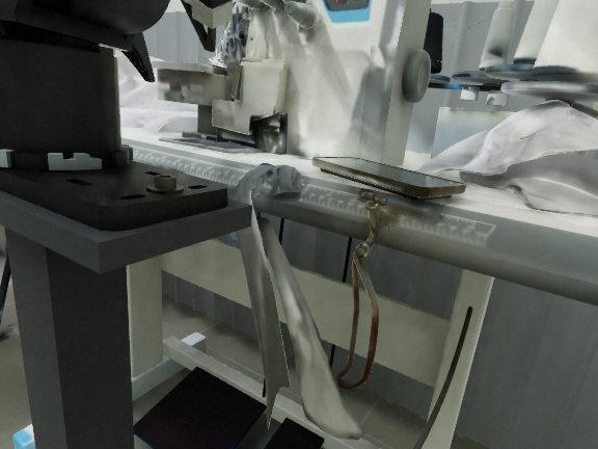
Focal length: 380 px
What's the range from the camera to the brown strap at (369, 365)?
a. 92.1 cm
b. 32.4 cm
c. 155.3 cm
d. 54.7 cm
b
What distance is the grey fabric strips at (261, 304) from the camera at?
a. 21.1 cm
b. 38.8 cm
b
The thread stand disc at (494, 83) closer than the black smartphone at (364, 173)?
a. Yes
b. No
b
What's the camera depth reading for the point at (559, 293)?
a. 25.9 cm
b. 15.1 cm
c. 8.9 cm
a
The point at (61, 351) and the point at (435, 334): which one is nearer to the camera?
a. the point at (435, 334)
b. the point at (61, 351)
b
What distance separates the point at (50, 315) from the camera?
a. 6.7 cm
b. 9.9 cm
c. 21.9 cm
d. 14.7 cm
c
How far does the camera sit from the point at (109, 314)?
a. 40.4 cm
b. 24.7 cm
b
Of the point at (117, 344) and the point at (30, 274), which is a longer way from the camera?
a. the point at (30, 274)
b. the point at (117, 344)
b
